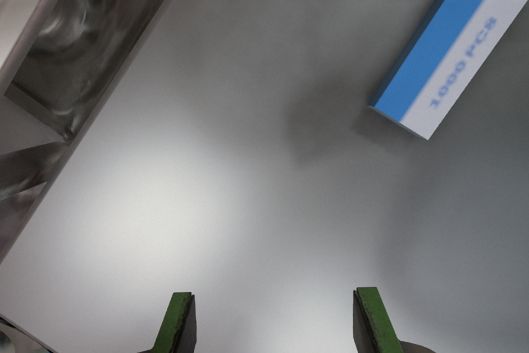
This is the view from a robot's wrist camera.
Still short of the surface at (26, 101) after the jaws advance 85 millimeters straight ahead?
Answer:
yes
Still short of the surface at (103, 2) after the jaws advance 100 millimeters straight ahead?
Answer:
yes
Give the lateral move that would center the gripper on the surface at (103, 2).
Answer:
Roughly 13.2 centimeters left for the surface at (103, 2).
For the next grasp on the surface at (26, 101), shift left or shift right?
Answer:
Left, judging by the image.
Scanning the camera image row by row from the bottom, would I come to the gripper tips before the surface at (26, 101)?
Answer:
Yes.
